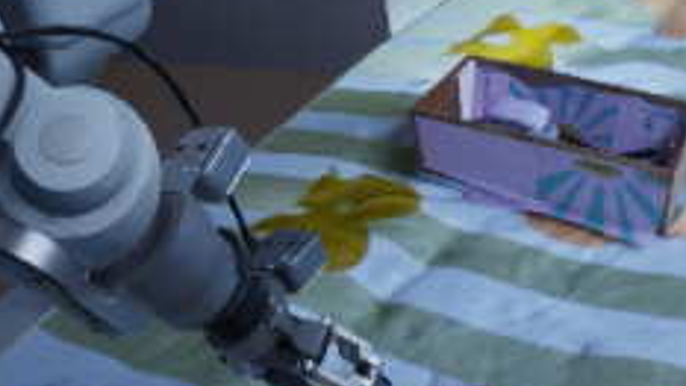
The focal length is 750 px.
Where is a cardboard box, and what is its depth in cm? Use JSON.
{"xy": [660, 125], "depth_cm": 90.6}
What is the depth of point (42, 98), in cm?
32.4
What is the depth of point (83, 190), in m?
0.320
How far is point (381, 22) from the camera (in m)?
2.331
